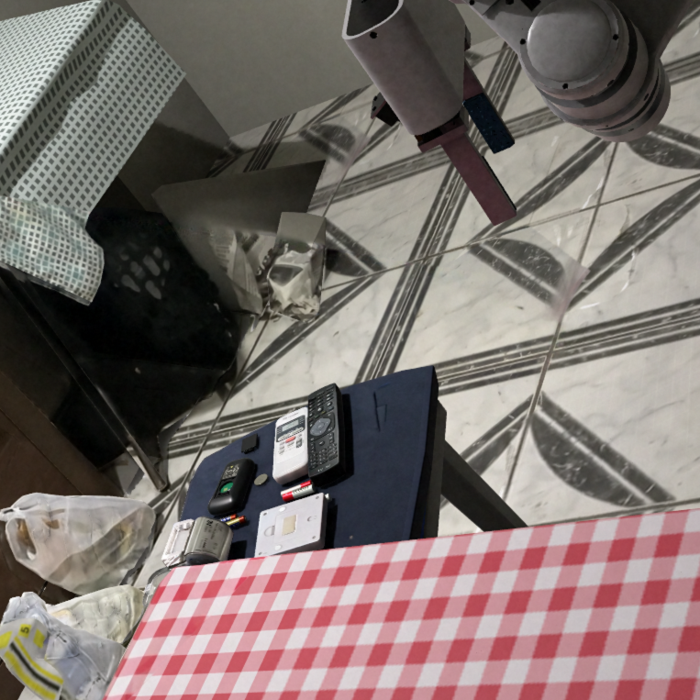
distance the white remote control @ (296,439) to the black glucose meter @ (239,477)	0.09 metres
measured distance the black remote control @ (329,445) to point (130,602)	1.22 metres
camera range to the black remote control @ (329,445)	1.83 metres
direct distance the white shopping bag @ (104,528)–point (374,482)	1.38 metres
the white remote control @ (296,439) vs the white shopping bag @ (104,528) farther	The white shopping bag
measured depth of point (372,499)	1.74 metres
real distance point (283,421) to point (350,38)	1.00 metres
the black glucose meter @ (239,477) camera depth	1.89 metres
